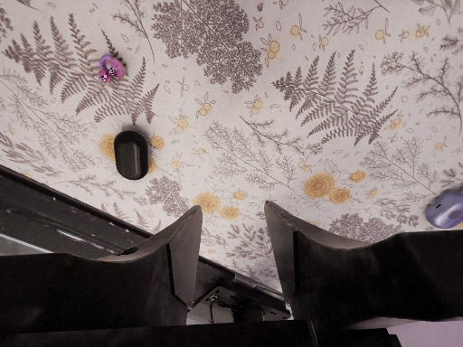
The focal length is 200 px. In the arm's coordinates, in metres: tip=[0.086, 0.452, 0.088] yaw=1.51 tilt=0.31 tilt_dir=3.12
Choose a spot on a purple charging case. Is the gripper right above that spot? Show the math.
Purple charging case: pixel (449, 209)
Going straight down, the gripper lands at: (230, 135)
Error right in the picture ~ 0.317 m
Error up in the picture ~ -0.122 m
Picture right, in the arm's axes = (cos(yaw), sin(yaw)) = (cos(1.51), sin(1.51)) = (0.061, 0.998)
Picture up, in the arm's axes = (-sin(yaw), cos(yaw)) = (-0.998, 0.061)
Move = error right * picture right + error up * picture up = 0.317 * (0.061, 0.998) + (-0.122) * (-0.998, 0.061) = (0.141, 0.309) m
Goal = tip + move = (0.086, 0.452) + (0.141, 0.309) = (0.227, 0.761) m
Length of the move = sqrt(0.141**2 + 0.309**2) = 0.340 m
Lined up (within 0.02 m)? 0.340 >= 0.02, so no
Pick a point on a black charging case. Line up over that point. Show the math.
Black charging case: pixel (127, 157)
Going straight down, the gripper lands at: (230, 135)
Error right in the picture ~ -0.125 m
Error up in the picture ~ -0.013 m
Picture right, in the arm's axes = (cos(yaw), sin(yaw)) = (cos(1.51), sin(1.51)) = (0.061, 0.998)
Picture up, in the arm's axes = (-sin(yaw), cos(yaw)) = (-0.998, 0.061)
Move = error right * picture right + error up * picture up = -0.125 * (0.061, 0.998) + (-0.013) * (-0.998, 0.061) = (0.005, -0.126) m
Goal = tip + move = (0.086, 0.452) + (0.005, -0.126) = (0.091, 0.326) m
Length of the move = sqrt(0.005**2 + (-0.126)**2) = 0.126 m
Lined up before moving (within 0.02 m)? 0.126 >= 0.02, so no
